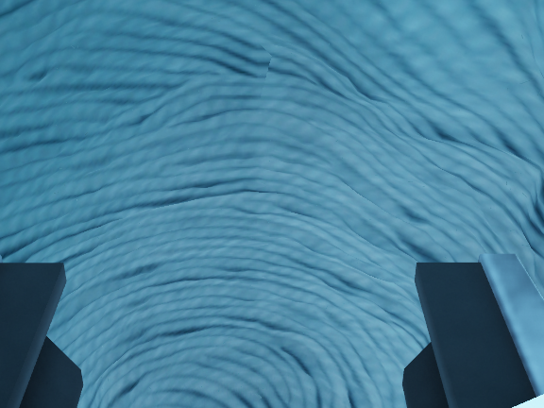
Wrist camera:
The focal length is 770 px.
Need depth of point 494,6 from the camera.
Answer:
roughly 0.119 m
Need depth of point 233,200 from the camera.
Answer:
roughly 0.179 m
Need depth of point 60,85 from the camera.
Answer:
roughly 0.131 m
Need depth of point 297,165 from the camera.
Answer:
roughly 0.169 m
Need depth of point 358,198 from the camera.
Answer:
roughly 0.170 m
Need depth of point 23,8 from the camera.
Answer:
roughly 0.114 m
